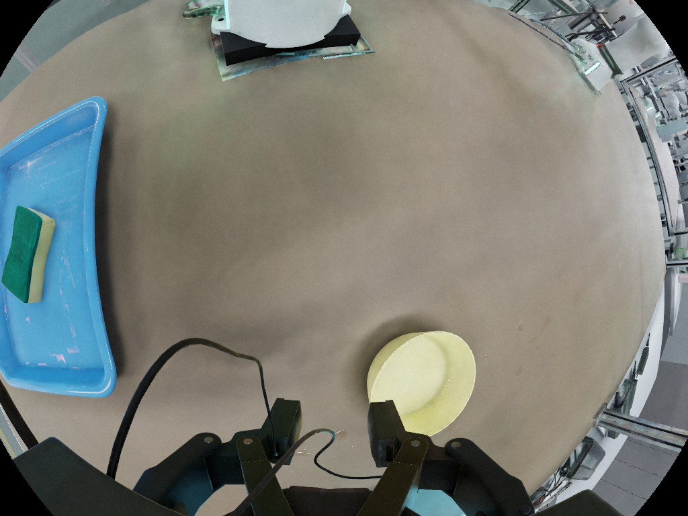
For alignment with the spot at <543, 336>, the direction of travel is right.
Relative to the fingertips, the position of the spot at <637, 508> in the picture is lower.
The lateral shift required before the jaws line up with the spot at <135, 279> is 8.0 in to the left.
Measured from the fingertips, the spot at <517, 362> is 12.1 in away.
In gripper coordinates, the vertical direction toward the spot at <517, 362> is down.
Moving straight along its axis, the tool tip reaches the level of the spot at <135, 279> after 1.8 in.
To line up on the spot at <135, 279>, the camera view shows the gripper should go up.
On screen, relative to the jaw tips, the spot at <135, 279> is higher.
